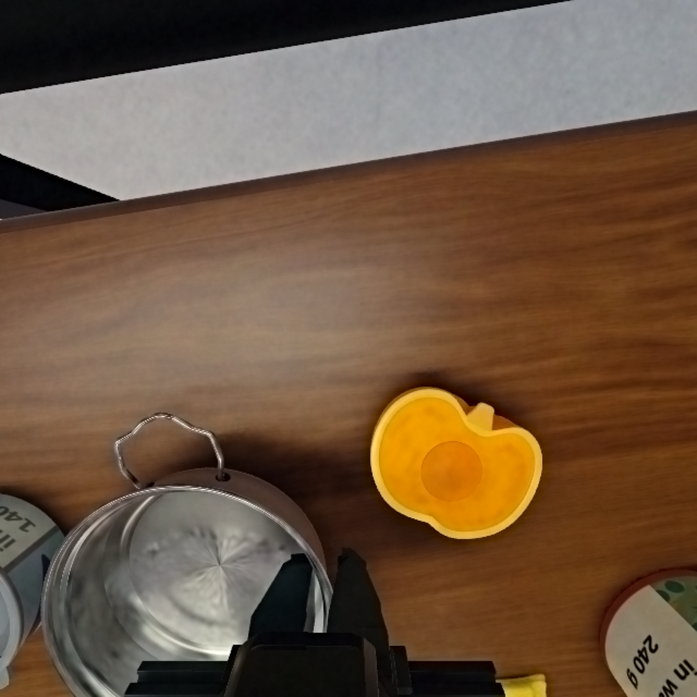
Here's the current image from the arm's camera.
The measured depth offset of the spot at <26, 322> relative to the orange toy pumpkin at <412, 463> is 0.021 metres.
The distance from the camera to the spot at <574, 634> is 0.177 metres.
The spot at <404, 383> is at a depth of 0.160 metres.
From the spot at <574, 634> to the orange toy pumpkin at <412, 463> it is 0.126 metres.
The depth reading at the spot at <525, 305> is 0.155 metres.
